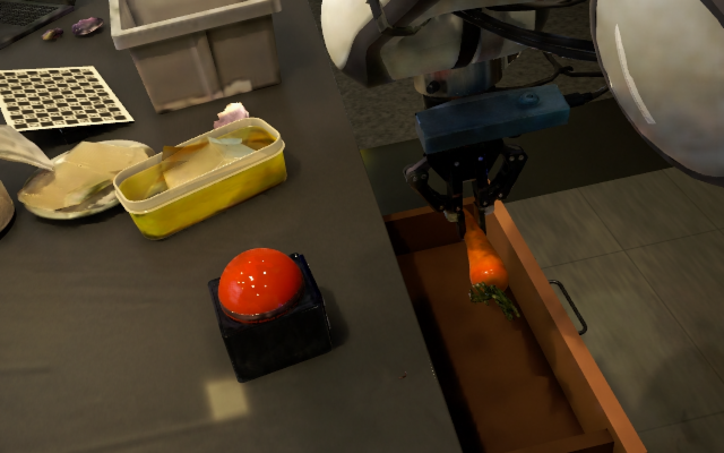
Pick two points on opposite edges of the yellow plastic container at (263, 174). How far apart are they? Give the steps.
Real size ≈ 23.3 cm
Edges: (126, 211), (283, 141)
Apparent size = √((283 − 126)² + (211 − 141)²) = 172 px
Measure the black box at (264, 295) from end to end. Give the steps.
Real size ≈ 13.2 cm
Edges: (248, 250), (289, 365)
Apparent size = √((289 − 248)² + (365 − 250)²) = 122 px
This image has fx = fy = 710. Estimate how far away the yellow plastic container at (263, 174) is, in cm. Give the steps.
Depth = focal length × real size ÷ apparent size = 710 × 23.3 ÷ 172 = 96.2 cm
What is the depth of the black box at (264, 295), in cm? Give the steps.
Depth = focal length × real size ÷ apparent size = 710 × 13.2 ÷ 122 = 76.8 cm
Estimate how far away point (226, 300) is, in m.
0.72
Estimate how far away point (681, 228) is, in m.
2.20
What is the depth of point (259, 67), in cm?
125.7
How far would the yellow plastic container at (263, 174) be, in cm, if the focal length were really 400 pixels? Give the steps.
Depth = focal length × real size ÷ apparent size = 400 × 23.3 ÷ 172 = 54.2 cm
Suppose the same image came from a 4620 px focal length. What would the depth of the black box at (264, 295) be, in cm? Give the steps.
Depth = focal length × real size ÷ apparent size = 4620 × 13.2 ÷ 122 = 499.9 cm
